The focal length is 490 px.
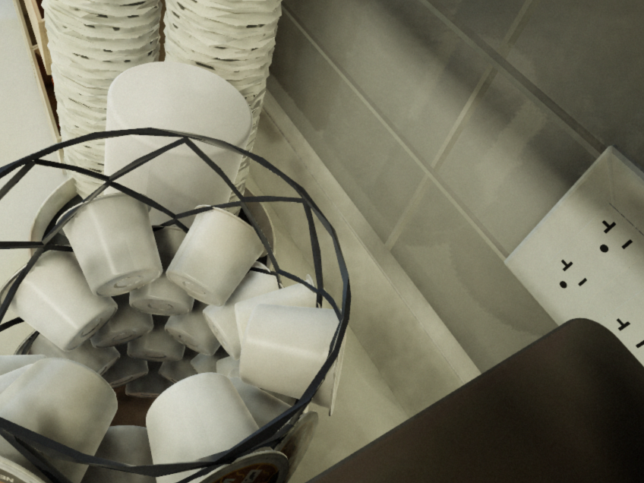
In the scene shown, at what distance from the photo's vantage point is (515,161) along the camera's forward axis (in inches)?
12.75

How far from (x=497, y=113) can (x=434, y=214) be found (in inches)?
4.11

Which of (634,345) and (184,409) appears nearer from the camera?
(184,409)

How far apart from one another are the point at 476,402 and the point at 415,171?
0.961 feet

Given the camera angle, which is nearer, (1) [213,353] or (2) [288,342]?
(2) [288,342]

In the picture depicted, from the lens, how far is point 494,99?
1.063 feet

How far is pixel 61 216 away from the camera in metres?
0.267

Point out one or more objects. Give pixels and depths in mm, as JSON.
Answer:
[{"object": "pod carousel", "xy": [222, 375], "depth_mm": 207}]

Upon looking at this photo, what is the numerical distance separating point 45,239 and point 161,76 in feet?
0.462

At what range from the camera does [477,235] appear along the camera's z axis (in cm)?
37.0

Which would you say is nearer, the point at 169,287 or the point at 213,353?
the point at 169,287

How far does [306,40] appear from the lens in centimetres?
48.3

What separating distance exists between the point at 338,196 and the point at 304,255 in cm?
10.2

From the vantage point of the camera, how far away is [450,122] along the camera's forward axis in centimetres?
36.0

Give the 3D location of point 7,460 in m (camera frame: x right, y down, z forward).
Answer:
(-0.095, 0.066, 0.154)

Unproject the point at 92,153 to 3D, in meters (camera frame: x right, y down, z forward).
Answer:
(-0.216, -0.084, 0.469)

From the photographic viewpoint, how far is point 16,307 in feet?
0.883

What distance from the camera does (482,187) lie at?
0.353 metres
